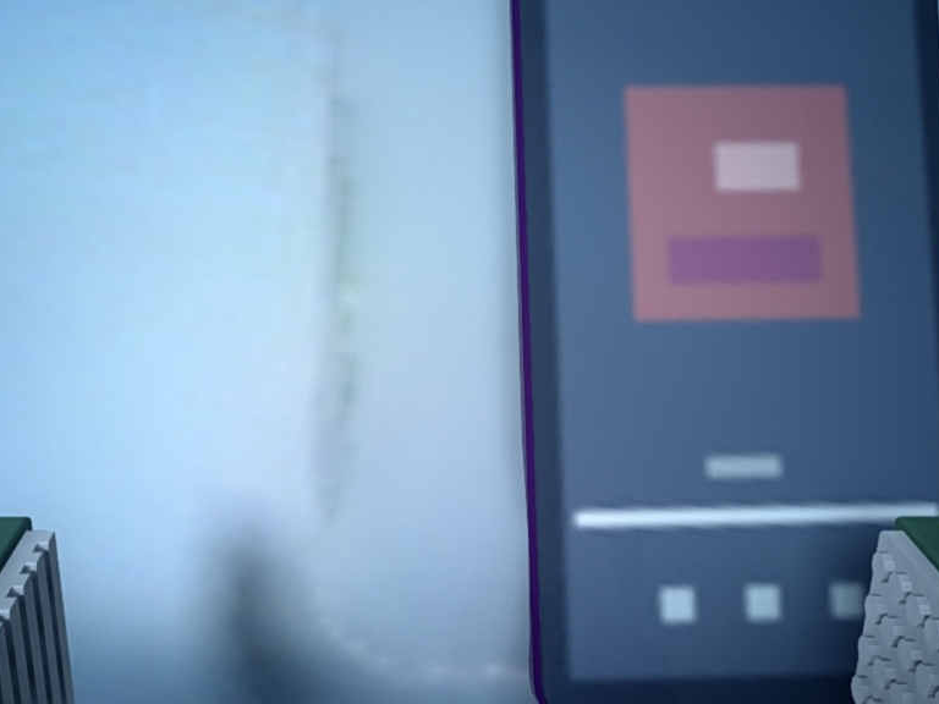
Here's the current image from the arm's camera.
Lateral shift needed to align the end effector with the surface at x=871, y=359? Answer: 0.072 m to the right
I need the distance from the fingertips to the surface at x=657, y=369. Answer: roughly 0.064 m
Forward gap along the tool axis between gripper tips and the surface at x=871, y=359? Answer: roughly 0.055 m
